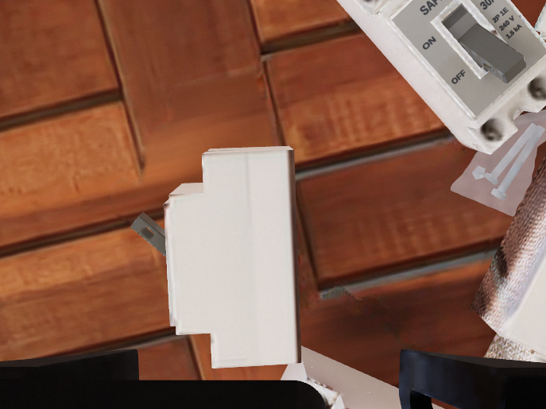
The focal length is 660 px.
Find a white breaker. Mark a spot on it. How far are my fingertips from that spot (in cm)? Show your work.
Where the fingertips would meet: at (268, 371), depth ~ 19.1 cm
White breaker: at (220, 285), depth ~ 23.8 cm
Ahead = object depth - fingertip depth = 23.8 - 19.1 = 4.7 cm
Right of the fingertips ~ -1.8 cm
Down from the fingertips ~ -1.7 cm
Straight-line distance = sqrt(ahead**2 + right**2 + down**2) = sqrt(4.7**2 + (-1.8)**2 + (-1.7)**2) = 5.3 cm
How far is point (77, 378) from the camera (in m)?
0.14
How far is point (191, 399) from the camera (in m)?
0.11
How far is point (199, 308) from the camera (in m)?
0.24
